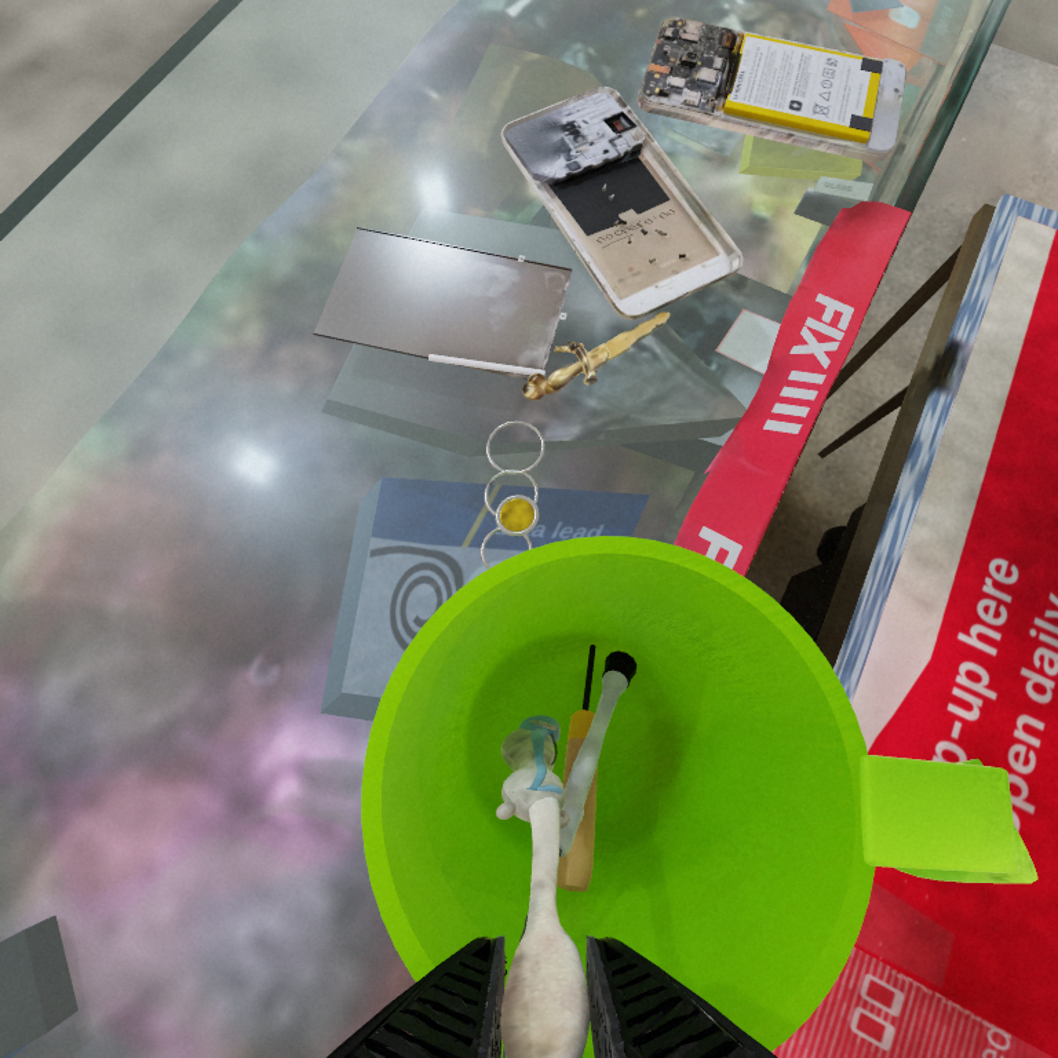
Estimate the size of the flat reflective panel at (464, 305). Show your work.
Actual size: about 12.8 cm
Edges: (336, 280), (557, 324)
Apparent size = sqrt((557 - 336)^2 + (324 - 280)^2) = 225 px
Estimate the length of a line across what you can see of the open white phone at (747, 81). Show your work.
Actual size: about 14.0 cm
Edges: (649, 60), (874, 110)
Apparent size = sqrt((874 - 649)^2 + (110 - 60)^2) = 230 px
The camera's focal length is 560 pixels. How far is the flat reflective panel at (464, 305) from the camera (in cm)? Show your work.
Distance = focal length * actual size / apparent size = 560 * 12.8 / 225 = 31.9 cm
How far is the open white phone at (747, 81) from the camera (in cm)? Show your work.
Distance = focal length * actual size / apparent size = 560 * 14.0 / 230 = 34.1 cm
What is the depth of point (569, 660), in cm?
25.4
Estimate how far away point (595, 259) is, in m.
0.32
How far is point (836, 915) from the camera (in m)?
0.12
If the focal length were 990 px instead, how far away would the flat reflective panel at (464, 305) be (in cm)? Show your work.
Distance = focal length * actual size / apparent size = 990 * 12.8 / 225 = 56.3 cm
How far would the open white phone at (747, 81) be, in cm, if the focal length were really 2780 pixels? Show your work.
Distance = focal length * actual size / apparent size = 2780 * 14.0 / 230 = 169.2 cm
